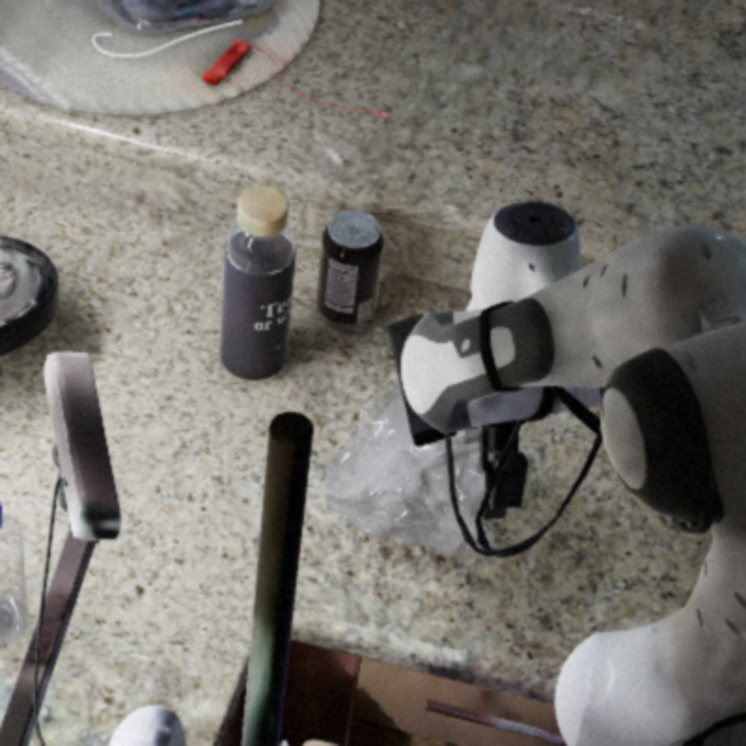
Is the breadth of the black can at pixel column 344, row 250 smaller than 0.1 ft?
no
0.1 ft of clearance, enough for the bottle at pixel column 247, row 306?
no
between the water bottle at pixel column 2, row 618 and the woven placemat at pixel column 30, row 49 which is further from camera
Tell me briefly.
The woven placemat is farther.
